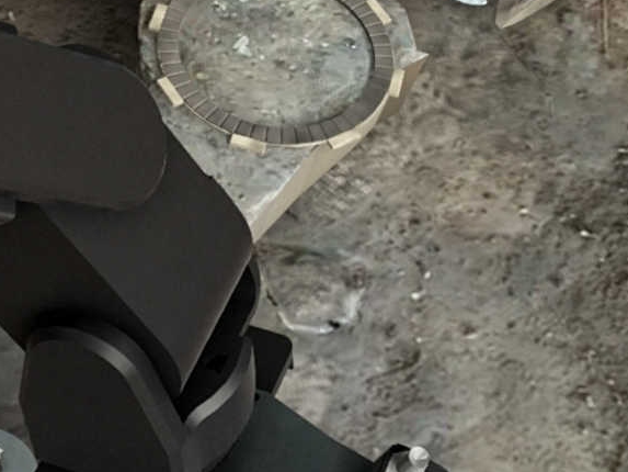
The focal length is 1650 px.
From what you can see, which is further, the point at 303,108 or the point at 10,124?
the point at 303,108

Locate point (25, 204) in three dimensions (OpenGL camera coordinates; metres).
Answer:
(-0.080, 0.009, -0.462)

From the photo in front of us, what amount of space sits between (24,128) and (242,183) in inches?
12.22

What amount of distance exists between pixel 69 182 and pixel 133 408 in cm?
8.6

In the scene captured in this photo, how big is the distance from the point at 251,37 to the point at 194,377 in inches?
11.64

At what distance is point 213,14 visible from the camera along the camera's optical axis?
80.2 centimetres

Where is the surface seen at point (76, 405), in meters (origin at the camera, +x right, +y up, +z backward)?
(-0.074, -0.053, -0.517)

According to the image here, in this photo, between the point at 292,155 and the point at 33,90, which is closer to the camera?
the point at 33,90

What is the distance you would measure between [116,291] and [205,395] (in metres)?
0.069

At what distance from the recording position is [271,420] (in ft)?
1.908

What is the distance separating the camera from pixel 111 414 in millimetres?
513

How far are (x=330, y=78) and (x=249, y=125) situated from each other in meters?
0.053

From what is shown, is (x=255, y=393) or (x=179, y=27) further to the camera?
(x=179, y=27)

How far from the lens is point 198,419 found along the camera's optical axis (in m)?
0.530

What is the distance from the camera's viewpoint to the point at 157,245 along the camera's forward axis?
0.493 meters

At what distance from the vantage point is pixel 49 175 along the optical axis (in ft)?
1.471

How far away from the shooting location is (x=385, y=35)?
80.7 centimetres

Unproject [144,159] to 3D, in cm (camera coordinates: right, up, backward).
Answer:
(-4.9, 2.2, -47.7)

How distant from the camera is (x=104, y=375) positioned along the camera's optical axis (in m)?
0.497

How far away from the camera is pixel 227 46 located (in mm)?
792

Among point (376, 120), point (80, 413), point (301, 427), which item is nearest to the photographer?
point (80, 413)

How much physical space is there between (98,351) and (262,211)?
0.873 feet

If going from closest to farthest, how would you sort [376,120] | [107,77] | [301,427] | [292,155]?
[107,77]
[301,427]
[292,155]
[376,120]
